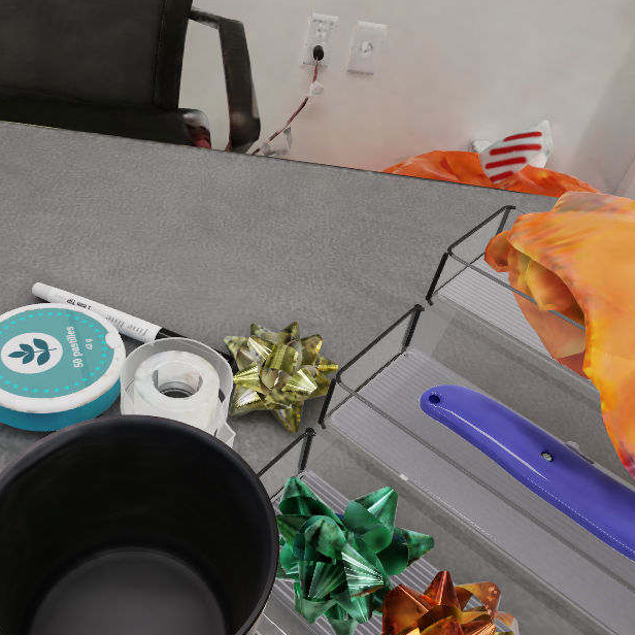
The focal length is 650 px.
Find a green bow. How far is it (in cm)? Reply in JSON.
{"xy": [333, 552], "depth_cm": 24.8}
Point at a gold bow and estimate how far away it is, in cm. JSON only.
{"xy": [285, 363], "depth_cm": 33.9}
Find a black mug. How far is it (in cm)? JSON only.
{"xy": [155, 614], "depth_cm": 23.3}
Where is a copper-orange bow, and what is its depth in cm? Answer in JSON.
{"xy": [432, 633], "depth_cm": 23.6}
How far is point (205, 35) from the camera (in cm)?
161.5
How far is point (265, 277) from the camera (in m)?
0.44
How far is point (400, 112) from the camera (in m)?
1.74
